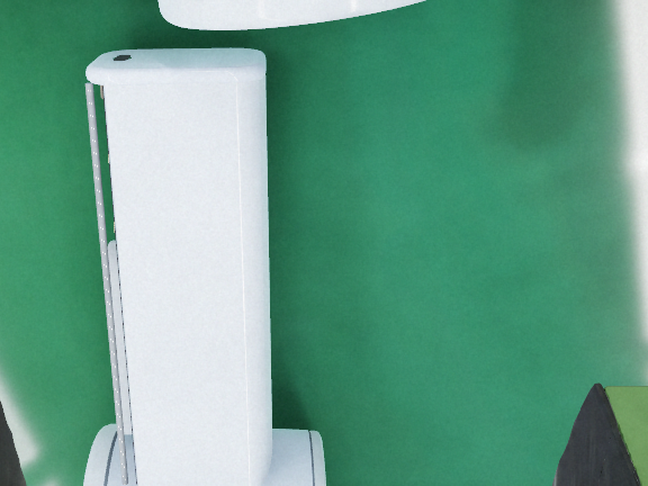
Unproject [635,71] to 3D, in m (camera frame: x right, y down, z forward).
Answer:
(0.072, -0.040, 0.204)

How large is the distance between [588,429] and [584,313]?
11.9cm

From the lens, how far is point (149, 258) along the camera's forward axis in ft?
0.61

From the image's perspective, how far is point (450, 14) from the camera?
197mm

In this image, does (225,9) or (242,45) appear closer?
(225,9)

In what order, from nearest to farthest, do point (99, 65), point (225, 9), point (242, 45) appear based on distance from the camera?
point (225, 9), point (99, 65), point (242, 45)

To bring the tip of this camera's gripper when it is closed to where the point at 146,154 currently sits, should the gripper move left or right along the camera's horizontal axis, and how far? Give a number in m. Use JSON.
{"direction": "left", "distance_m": 0.031}

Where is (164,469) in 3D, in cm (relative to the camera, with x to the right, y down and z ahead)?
(-3.8, 5.4, 20.5)

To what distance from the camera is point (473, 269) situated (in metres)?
0.23

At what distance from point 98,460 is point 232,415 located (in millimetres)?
38

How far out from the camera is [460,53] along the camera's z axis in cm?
20.1

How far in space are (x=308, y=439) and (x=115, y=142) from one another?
0.10 meters

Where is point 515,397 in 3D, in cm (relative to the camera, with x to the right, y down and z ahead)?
(5.4, 4.3, 24.6)

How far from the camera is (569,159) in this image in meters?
0.21

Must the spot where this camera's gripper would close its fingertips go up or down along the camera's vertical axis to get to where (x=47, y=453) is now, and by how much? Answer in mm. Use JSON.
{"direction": "down", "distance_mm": 41}

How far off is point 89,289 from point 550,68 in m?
0.13

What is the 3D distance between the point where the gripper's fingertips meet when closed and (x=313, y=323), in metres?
0.10

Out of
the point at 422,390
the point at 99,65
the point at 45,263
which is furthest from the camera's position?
the point at 422,390

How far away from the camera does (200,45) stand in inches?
7.85

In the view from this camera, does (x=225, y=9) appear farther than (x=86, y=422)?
No

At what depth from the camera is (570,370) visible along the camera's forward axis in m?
0.24

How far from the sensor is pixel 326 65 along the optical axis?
202 mm

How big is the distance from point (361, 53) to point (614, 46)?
57mm

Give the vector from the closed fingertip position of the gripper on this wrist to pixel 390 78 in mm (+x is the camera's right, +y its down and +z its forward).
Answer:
(21, -60, 71)

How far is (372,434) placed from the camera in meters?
0.25

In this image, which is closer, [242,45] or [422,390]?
[242,45]

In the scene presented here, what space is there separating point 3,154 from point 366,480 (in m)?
0.14
